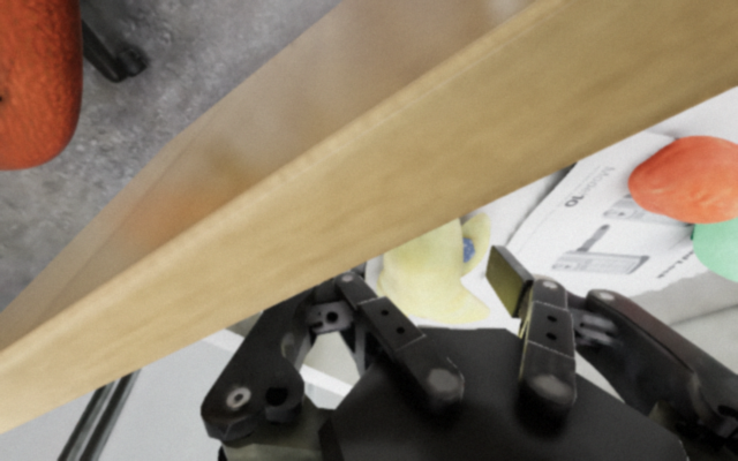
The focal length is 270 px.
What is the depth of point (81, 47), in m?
0.35
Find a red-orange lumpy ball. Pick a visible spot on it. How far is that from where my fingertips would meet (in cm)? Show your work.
Where the fingertips would meet: at (425, 253), depth ≈ 16.7 cm
Red-orange lumpy ball: at (695, 188), depth ≈ 15.1 cm
Forward = object depth - fingertip depth = 15.1 - 16.7 = -1.6 cm
Right of the fingertips ≈ 14.6 cm
Down from the fingertips ≈ -3.7 cm
Straight-line distance = √(forward² + right² + down²) = √((-1.6)² + 14.6² + (-3.7)²) = 15.1 cm
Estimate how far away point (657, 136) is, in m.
0.16
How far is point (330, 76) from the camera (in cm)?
4.7
